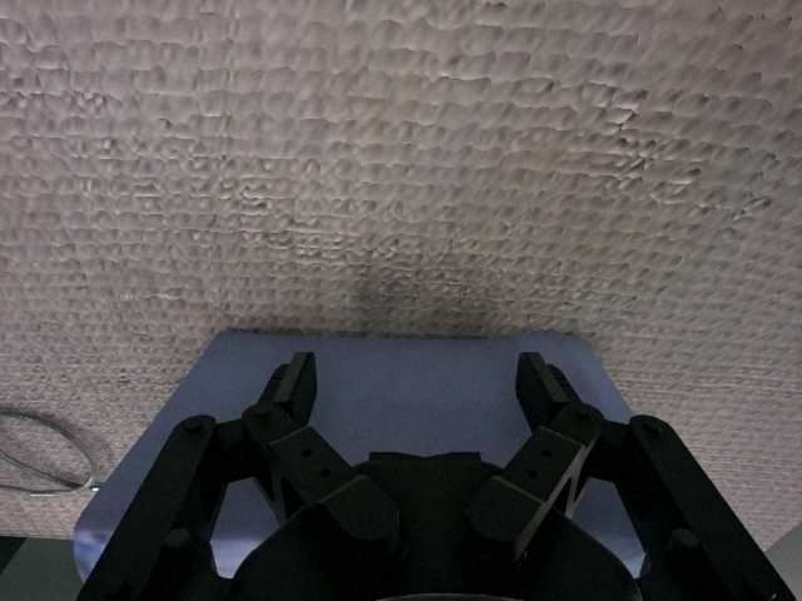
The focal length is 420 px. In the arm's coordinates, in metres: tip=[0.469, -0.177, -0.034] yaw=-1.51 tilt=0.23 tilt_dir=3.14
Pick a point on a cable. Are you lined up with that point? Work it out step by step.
Cable: at (11, 488)
Spot straight below the gripper: (415, 315)
Offset right in the picture ≈ -0.277 m
Offset up in the picture ≈ -0.147 m
Picture right, in the arm's axes = (cos(yaw), sin(yaw)) = (cos(-1.51), sin(-1.51)) = (0.061, -0.998)
Picture up, in the arm's axes = (-sin(yaw), cos(yaw)) = (0.998, 0.061)
Move = offset right · picture right + offset up · picture up = -0.277 · (0.061, -0.998) + (-0.147) · (0.998, 0.061) = (-0.164, 0.267) m
New position = tip + move = (0.469, -0.177) + (-0.164, 0.267) = (0.305, 0.090) m
Distance to move = √((-0.164)² + 0.267²) = 0.313 m
Lined up (within 0.02 m)? 0.313 ≥ 0.02, so no
